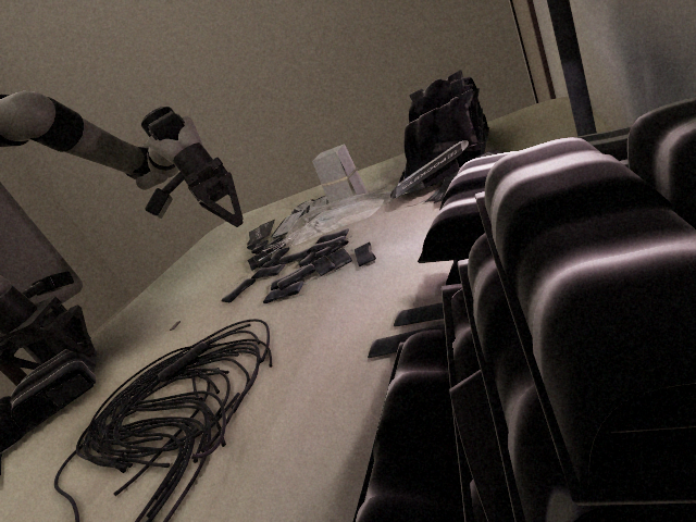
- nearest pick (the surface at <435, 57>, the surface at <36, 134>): the surface at <36, 134>
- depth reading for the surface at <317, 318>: 0.503 meters
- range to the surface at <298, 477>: 0.314 meters
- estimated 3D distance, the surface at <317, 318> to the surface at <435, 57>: 2.198 meters
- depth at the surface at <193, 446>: 0.395 meters
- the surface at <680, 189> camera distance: 0.155 meters
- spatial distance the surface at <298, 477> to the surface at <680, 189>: 0.287 meters
